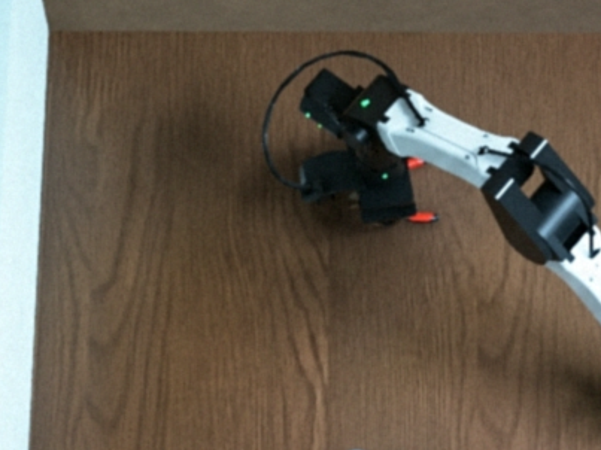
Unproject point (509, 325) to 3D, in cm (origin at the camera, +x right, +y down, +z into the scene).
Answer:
(25.2, 12.2, 437.1)

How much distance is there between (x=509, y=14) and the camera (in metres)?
4.474

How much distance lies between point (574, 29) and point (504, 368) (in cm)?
45.7

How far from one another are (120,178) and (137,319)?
189 millimetres

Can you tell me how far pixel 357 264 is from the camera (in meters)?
4.407

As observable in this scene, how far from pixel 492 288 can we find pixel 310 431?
0.939 ft

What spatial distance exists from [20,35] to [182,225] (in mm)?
359

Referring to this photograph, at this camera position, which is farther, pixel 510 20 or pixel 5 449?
pixel 510 20

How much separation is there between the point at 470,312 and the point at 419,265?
8.6cm

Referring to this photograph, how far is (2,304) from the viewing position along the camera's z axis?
4.049 meters

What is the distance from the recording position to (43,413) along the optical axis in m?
4.344

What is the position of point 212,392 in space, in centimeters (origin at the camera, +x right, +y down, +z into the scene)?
(-10.6, 20.1, 434.8)

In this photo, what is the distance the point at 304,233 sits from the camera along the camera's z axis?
442.5 centimetres

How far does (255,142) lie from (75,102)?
23.2 centimetres

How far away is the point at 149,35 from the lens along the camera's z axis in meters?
4.535

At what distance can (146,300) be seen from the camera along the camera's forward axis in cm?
439.7

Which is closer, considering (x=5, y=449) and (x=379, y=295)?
(x=5, y=449)

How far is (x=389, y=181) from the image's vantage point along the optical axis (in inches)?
169.90

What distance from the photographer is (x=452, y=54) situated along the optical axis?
177.67 inches

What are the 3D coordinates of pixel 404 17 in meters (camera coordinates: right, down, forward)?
(0.129, -0.258, 4.487)
